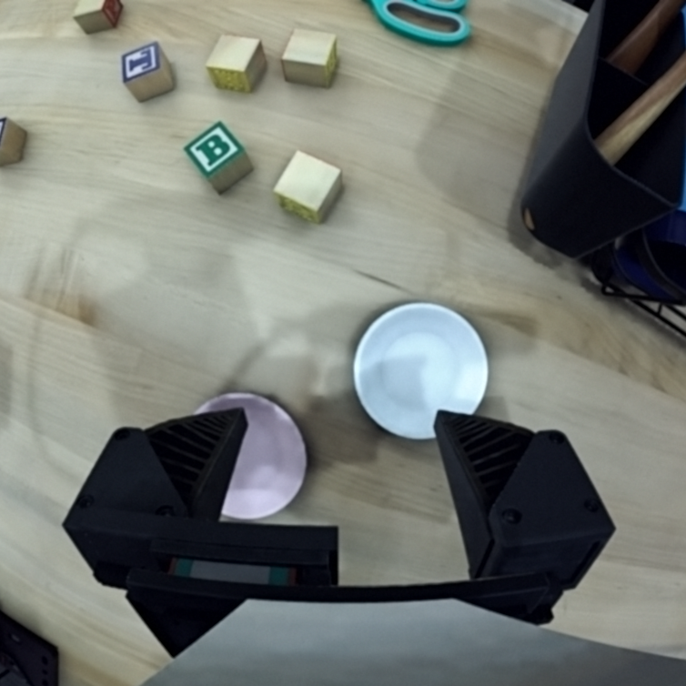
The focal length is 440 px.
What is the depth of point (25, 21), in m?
0.269
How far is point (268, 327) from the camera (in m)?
0.268
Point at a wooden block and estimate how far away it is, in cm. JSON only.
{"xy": [154, 72], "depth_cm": 24.0}
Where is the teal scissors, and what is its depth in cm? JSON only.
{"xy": [425, 6], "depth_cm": 26.0}
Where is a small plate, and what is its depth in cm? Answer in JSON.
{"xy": [409, 388], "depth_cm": 25.9}
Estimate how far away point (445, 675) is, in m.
0.035
